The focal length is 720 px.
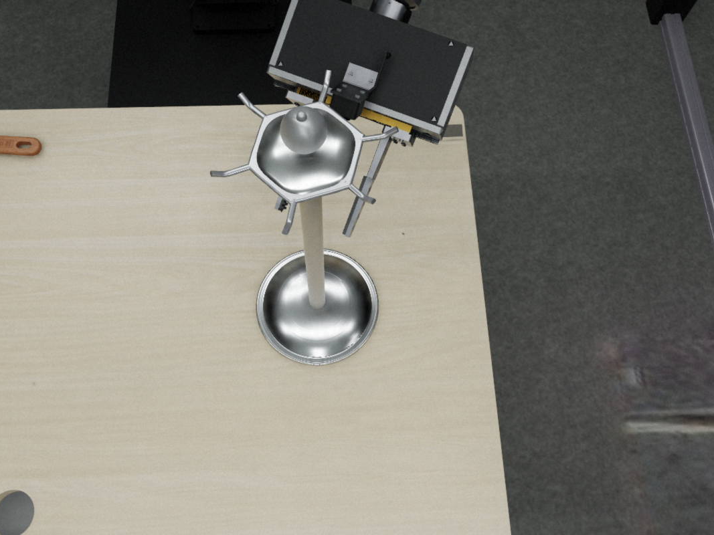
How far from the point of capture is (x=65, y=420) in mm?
827

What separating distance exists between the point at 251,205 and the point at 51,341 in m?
0.293

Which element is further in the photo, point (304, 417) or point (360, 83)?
point (304, 417)

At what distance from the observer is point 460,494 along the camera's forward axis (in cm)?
81.1

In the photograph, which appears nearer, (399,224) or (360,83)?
(360,83)

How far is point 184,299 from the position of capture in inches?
34.73

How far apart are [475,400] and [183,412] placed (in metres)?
0.341

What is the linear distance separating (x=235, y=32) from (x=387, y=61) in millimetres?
995

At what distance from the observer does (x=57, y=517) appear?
790 mm

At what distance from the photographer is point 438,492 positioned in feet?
2.660

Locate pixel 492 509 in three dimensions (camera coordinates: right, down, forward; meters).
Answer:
(0.151, 0.270, 0.806)

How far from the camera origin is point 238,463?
816 mm

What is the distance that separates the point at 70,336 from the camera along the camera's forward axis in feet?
2.827

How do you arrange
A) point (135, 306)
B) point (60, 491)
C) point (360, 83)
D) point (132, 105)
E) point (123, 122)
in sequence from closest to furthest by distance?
1. point (360, 83)
2. point (60, 491)
3. point (135, 306)
4. point (123, 122)
5. point (132, 105)

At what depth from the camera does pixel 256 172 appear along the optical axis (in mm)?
507

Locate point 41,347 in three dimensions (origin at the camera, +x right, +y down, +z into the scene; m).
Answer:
(-0.376, 0.095, 0.856)

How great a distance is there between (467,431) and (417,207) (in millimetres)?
288

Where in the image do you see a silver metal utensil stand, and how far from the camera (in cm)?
[332,305], 86.5 cm
